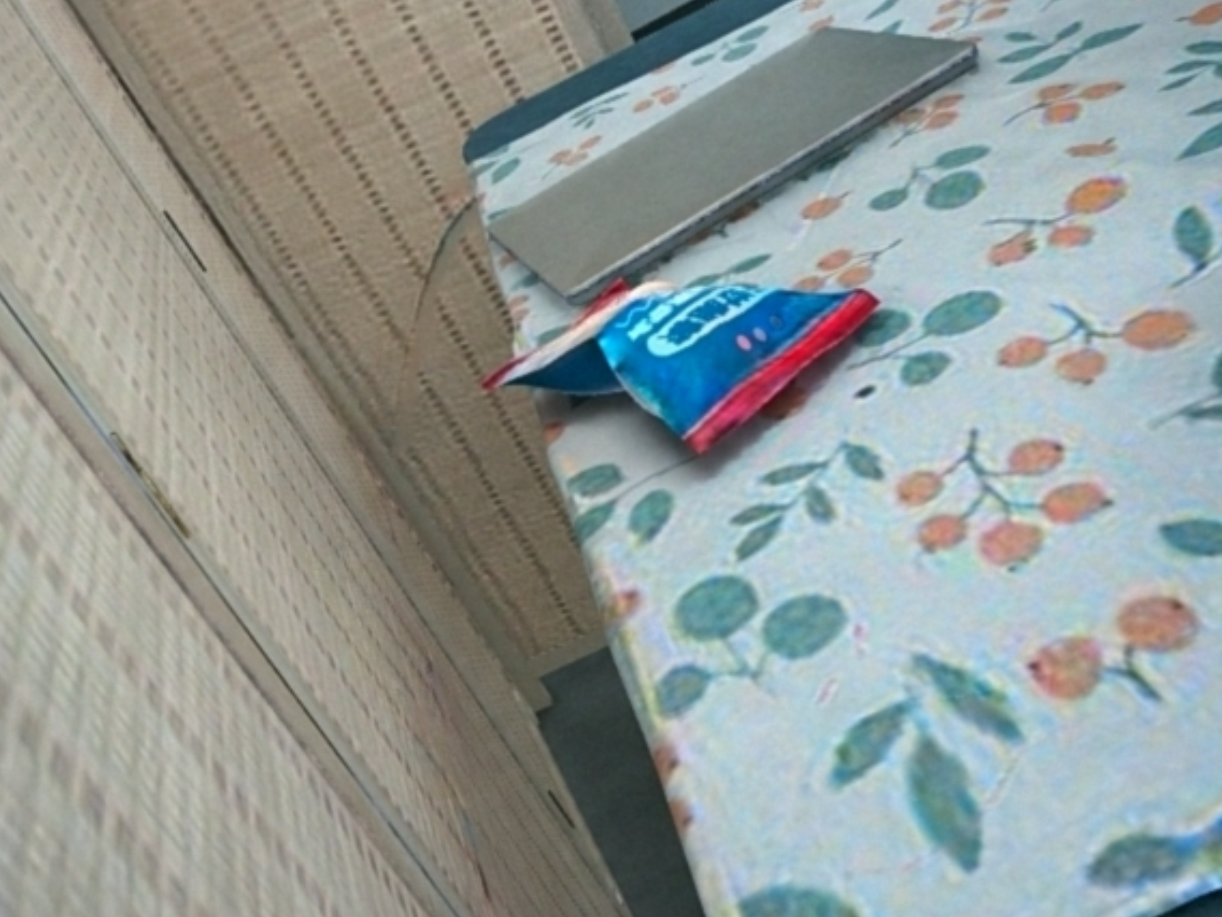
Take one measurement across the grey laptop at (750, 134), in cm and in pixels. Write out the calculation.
Physical size ≈ 30.7 cm
Edge pixels: (527, 269), (915, 36)
Size in pixels = √((915 − 527)² + (269 − 36)²) = 453 px
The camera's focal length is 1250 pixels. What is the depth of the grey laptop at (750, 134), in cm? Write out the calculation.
Depth = focal length × physical size / size in pixels = 1250 × 30.7 / 453 = 84.7 cm
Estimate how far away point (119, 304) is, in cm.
57.2
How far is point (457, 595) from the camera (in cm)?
157.8
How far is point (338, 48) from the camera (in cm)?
128.6
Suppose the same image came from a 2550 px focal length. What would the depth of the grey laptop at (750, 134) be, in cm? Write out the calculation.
Depth = focal length × physical size / size in pixels = 2550 × 30.7 / 453 = 172.8 cm
